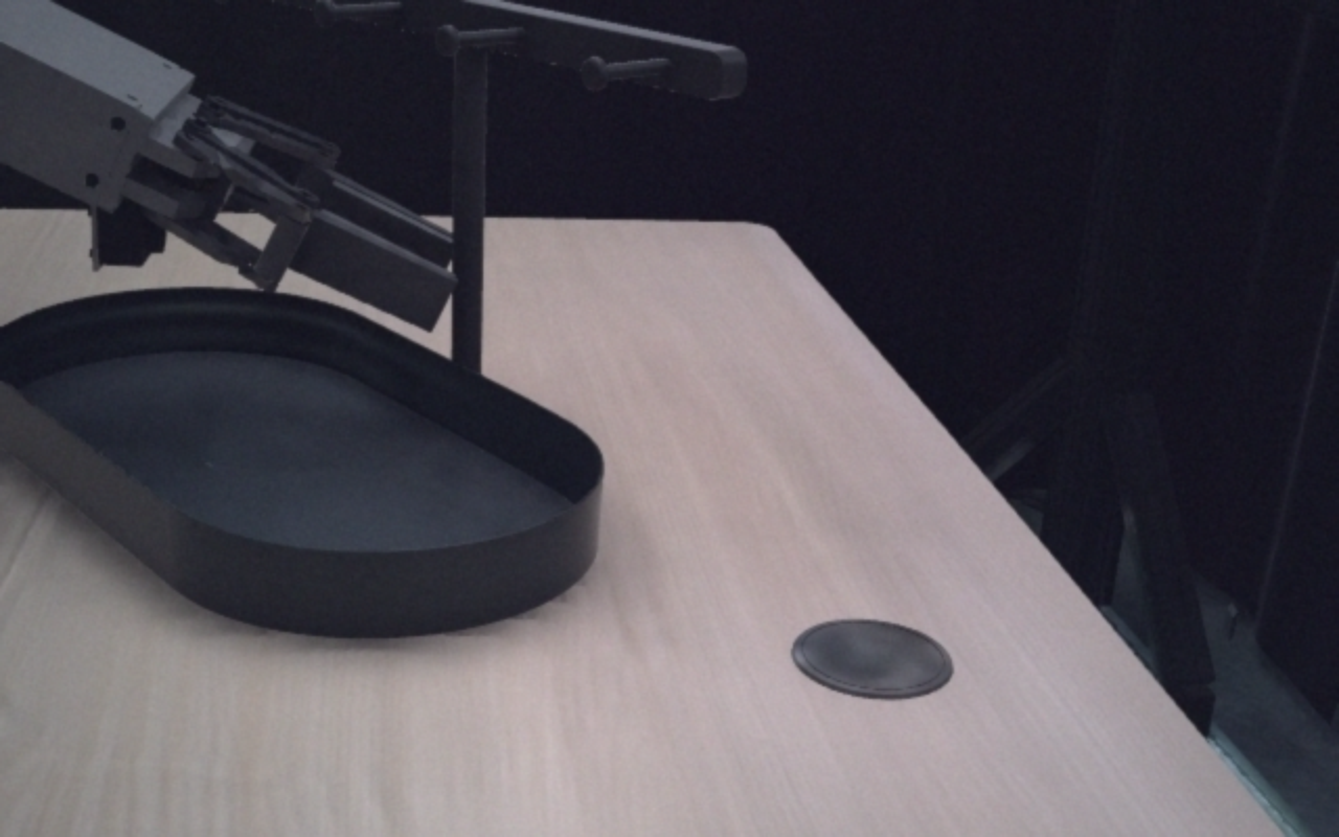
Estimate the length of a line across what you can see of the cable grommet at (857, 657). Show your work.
Actual size: about 5.1 cm
Edges: (791, 651), (953, 666)
Apparent size = sqrt((953 - 791)^2 + (666 - 651)^2) = 163 px
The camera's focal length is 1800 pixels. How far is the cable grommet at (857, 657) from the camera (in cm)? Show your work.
Depth = focal length * actual size / apparent size = 1800 * 5.1 / 163 = 56.3 cm
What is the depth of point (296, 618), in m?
0.56
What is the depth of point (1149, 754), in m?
0.53
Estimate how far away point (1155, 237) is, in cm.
180.5
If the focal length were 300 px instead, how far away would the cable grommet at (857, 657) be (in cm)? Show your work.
Depth = focal length * actual size / apparent size = 300 * 5.1 / 163 = 9.4 cm
